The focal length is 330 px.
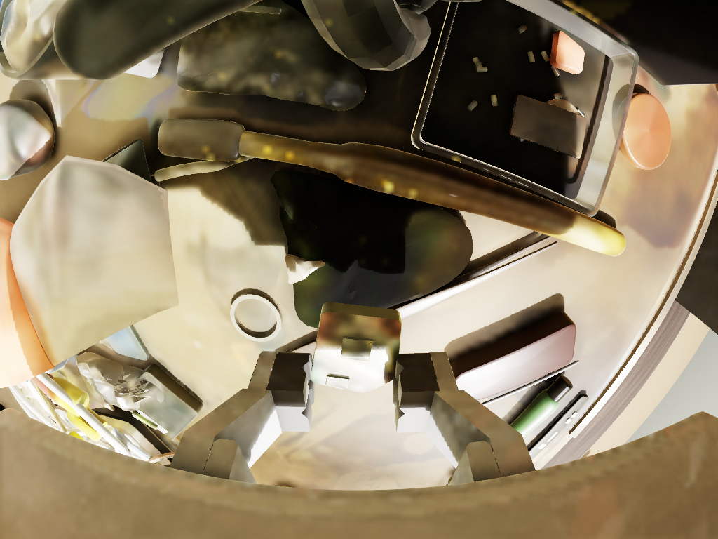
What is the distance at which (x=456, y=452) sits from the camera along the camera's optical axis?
7.2cm

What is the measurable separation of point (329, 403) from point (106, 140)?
0.168m

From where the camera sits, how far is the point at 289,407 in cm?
7.9

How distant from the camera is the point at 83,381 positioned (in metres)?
0.160

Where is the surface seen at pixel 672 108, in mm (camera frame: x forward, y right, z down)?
(88, 143, -73)

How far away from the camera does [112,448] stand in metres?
0.165

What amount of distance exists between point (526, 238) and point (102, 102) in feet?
0.640

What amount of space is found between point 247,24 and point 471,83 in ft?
0.266

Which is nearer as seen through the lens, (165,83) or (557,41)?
(557,41)

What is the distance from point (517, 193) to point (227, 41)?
0.115 m

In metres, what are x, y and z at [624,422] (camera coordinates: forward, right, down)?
(1.139, 1.318, 0.761)

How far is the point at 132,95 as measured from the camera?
0.104 metres

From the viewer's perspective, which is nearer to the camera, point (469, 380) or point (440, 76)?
point (440, 76)

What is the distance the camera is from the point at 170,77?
102mm

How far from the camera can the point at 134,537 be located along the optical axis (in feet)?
0.101

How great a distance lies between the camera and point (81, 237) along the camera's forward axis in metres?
0.063

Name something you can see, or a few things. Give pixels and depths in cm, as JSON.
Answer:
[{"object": "green screwdriver", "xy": [533, 410], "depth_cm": 14.2}]

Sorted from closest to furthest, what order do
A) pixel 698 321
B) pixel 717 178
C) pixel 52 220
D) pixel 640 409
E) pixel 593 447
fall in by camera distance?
pixel 52 220 → pixel 717 178 → pixel 698 321 → pixel 640 409 → pixel 593 447
